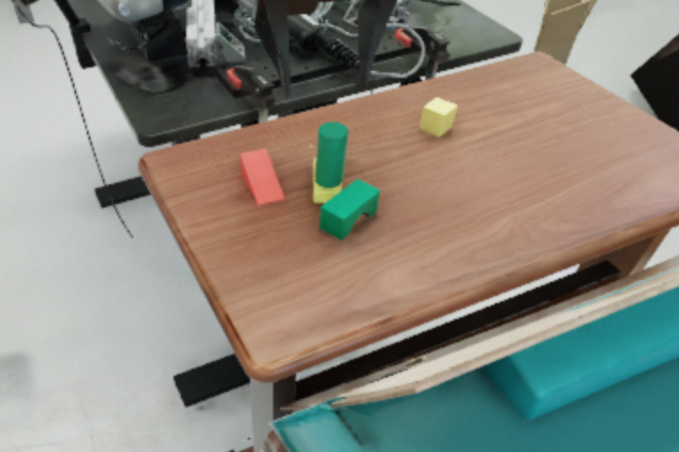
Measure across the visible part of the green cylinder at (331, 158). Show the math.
Real size: about 6.5 cm
Opposite edges: (329, 187), (334, 122)
Size in the image = sqrt((334 - 329)^2 + (187 - 122)^2) = 65 px
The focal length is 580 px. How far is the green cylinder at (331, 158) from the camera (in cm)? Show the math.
Depth = focal length * real size / size in the image = 580 * 6.5 / 65 = 58.0 cm
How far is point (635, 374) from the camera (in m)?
0.465
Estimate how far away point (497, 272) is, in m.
0.543
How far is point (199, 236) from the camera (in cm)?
58.4
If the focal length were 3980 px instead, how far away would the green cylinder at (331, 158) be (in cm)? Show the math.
Depth = focal length * real size / size in the image = 3980 * 6.5 / 65 = 398.0 cm
